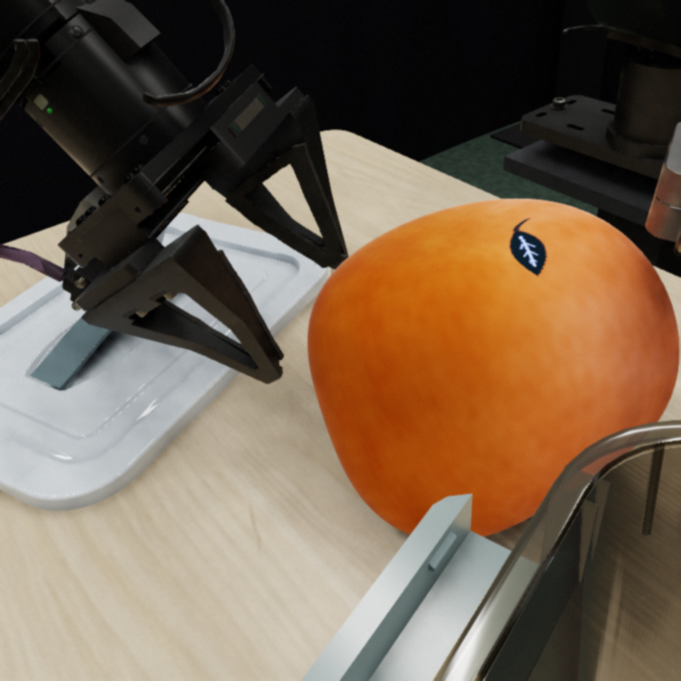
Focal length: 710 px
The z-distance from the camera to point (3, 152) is 1305 mm.
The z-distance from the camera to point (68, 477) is 323 mm.
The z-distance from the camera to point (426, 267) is 245 mm.
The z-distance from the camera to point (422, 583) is 154 mm.
